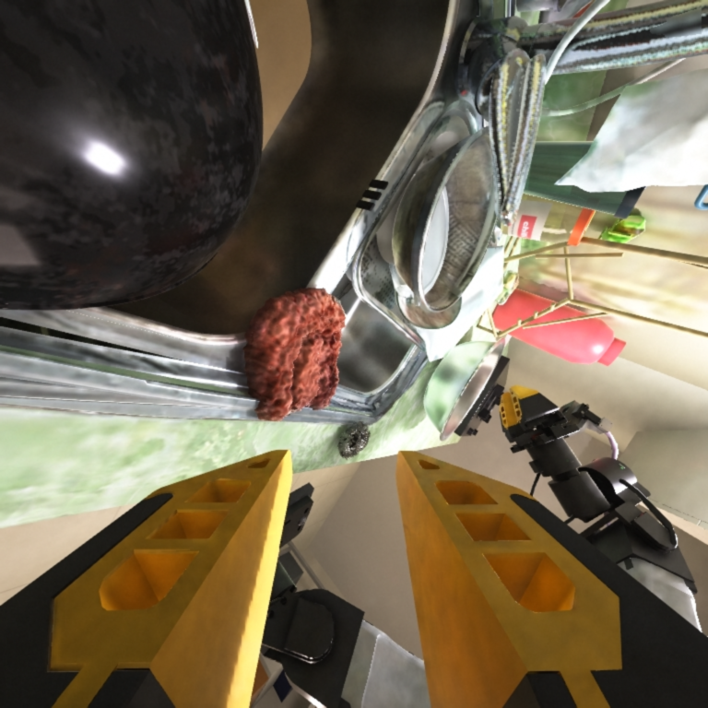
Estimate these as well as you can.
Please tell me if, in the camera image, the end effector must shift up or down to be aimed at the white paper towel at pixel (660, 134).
up

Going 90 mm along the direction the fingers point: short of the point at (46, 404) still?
nope

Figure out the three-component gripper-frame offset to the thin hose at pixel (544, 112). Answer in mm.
right 216 mm, then up 191 mm, then forward 299 mm

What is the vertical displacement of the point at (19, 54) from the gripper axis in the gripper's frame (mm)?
up 117 mm

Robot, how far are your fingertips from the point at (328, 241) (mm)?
~217 mm

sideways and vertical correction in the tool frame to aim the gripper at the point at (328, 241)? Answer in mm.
left 16 mm, then up 64 mm

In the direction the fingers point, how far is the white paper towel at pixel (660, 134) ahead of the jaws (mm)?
~227 mm

